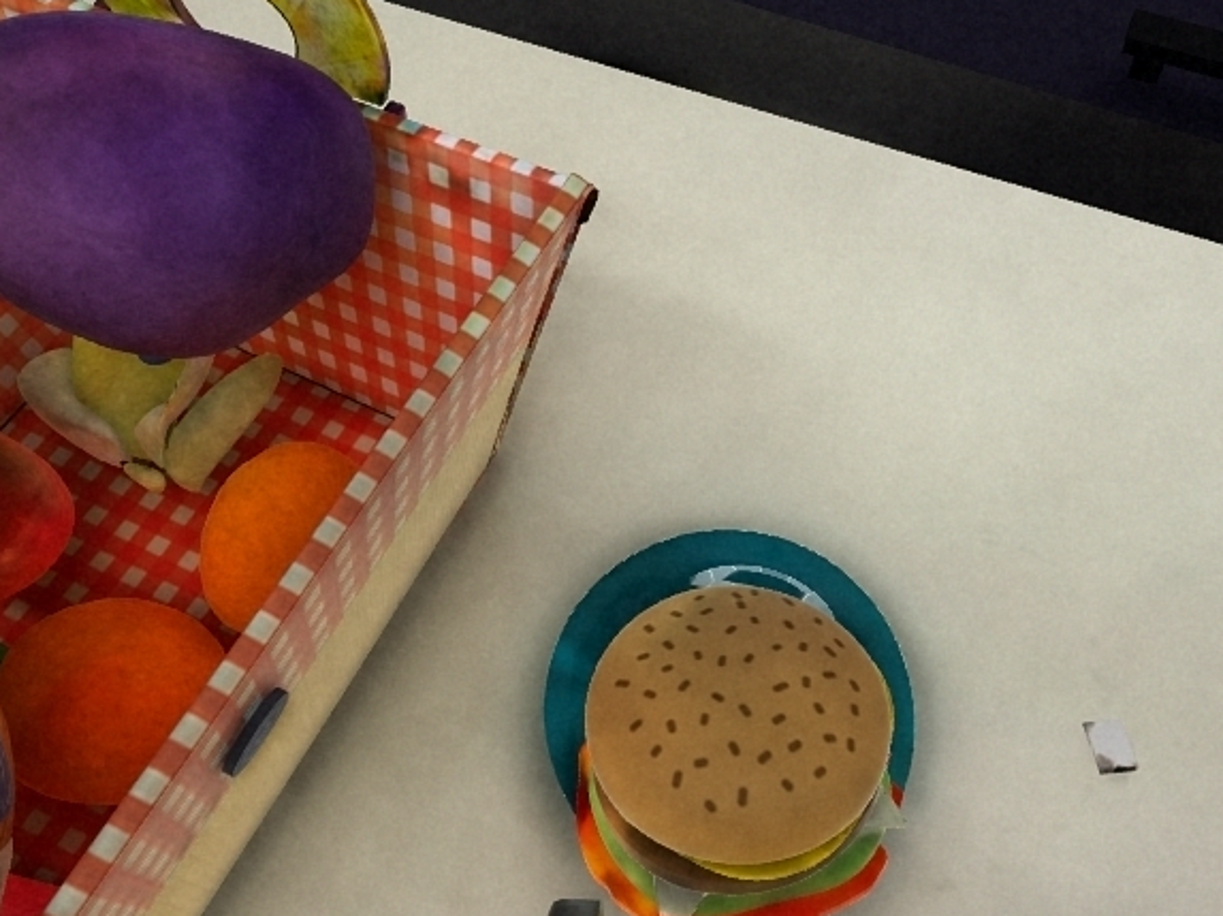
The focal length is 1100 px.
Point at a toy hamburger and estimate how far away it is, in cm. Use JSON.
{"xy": [775, 795], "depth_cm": 21.5}
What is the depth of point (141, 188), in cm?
19.8
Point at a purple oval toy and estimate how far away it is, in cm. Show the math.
Position in the image: (250, 188)
Edges: (112, 349), (159, 19)
Apparent size = √((159 − 112)² + (349 − 19)²) = 333 px
Actual size ≈ 6.5 cm
Distance from the camera = focal length × actual size ÷ apparent size = 1100 × 6.5 ÷ 333 = 21.5 cm
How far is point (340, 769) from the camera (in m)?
0.286
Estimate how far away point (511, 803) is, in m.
0.284
